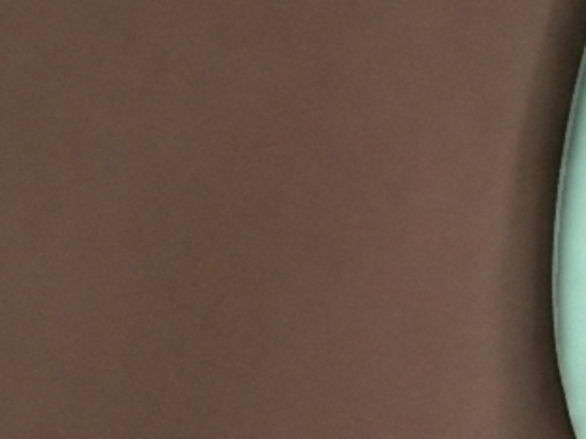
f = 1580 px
Give me the depth of pixel (553, 93). Answer in meters.
0.320 metres
Can you measure pixel (360, 223) to pixel (520, 232)? Answer in meters.
0.068 metres
Quick one: depth of pixel (520, 232)? Answer in meters.
0.318 metres
Which is closest to the camera between pixel (520, 351) and pixel (104, 134)?
Pixel (104, 134)
Please tell me the depth of pixel (436, 76) as seen from the camera. Answer in meters.
0.273 metres
Tell me if pixel (579, 287) is farther away than pixel (360, 223).
Yes
